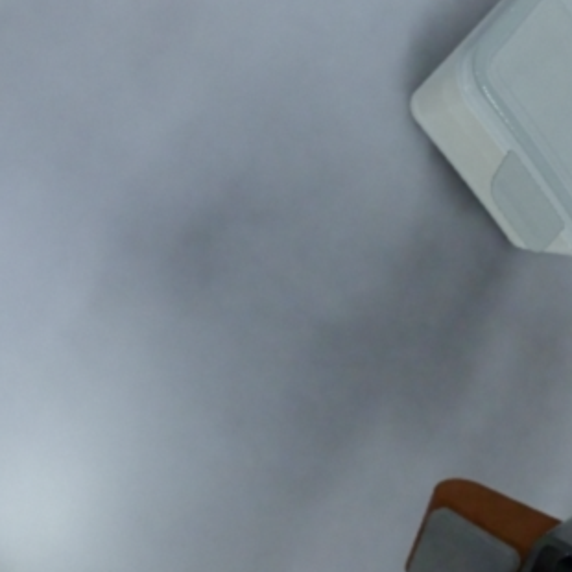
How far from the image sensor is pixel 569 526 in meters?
0.095

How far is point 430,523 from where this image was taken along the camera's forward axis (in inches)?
4.43

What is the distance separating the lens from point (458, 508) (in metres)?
0.112

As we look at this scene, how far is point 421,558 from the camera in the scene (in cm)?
11.3

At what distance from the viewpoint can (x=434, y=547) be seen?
0.111 meters

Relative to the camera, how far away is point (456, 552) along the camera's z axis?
0.106 metres

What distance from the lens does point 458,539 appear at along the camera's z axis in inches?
4.18
